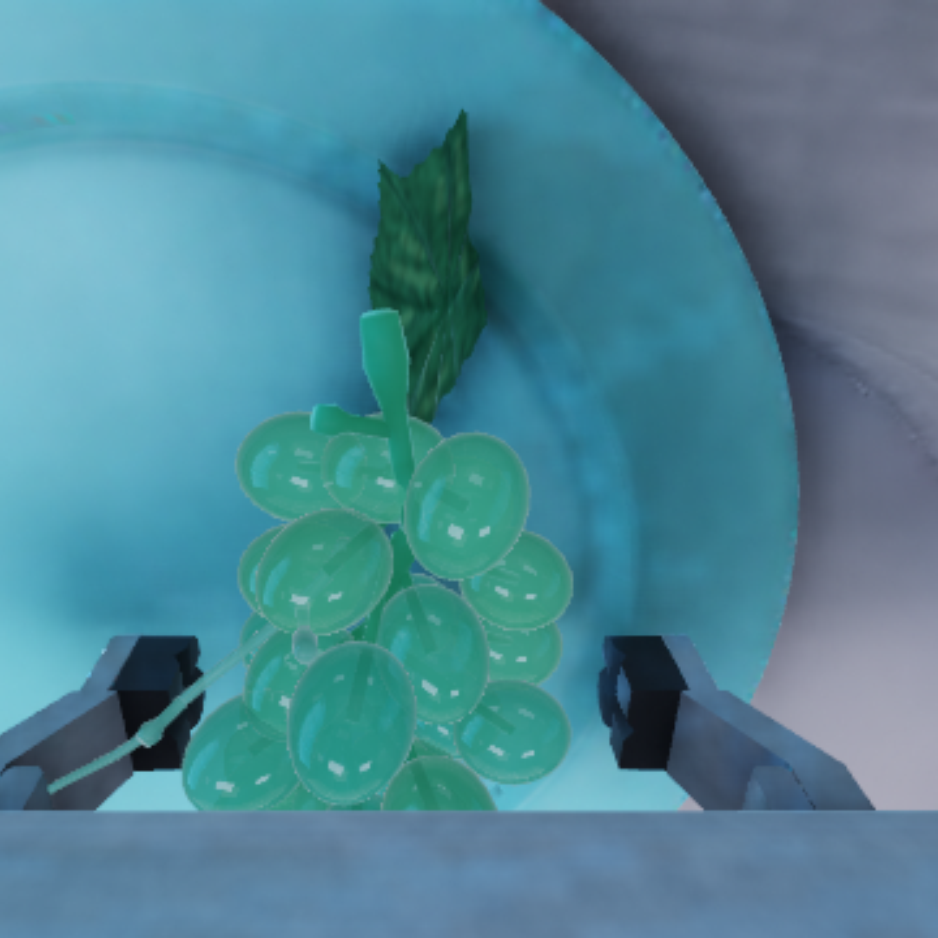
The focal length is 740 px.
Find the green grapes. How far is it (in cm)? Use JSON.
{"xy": [345, 686], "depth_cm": 8.9}
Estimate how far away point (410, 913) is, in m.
0.076
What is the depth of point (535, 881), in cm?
7.9
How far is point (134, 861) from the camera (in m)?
0.081
